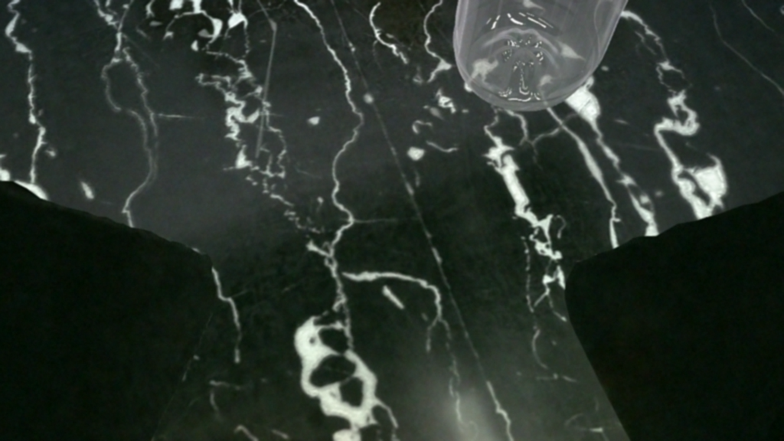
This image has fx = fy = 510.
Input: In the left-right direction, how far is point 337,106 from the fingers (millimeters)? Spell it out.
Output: twenty-five millimetres to the left
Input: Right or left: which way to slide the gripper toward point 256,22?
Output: left
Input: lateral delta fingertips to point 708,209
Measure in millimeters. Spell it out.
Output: one hundred thirty-two millimetres to the right
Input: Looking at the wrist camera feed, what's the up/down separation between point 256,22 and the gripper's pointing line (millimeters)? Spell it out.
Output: thirteen millimetres up
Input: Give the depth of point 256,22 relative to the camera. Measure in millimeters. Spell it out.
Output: two hundred fifty-six millimetres
